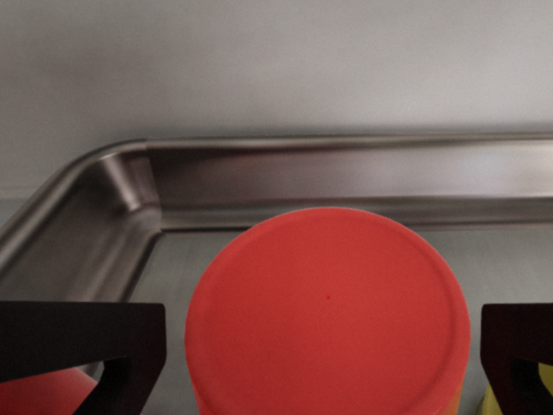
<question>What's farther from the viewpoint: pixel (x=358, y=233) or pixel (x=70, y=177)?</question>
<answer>pixel (x=70, y=177)</answer>
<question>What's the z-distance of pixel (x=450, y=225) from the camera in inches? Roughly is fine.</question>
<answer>9</answer>
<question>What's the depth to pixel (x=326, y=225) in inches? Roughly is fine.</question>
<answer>3</answer>
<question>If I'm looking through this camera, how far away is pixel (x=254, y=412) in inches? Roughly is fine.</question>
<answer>2</answer>
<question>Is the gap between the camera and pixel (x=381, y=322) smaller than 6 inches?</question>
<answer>yes</answer>
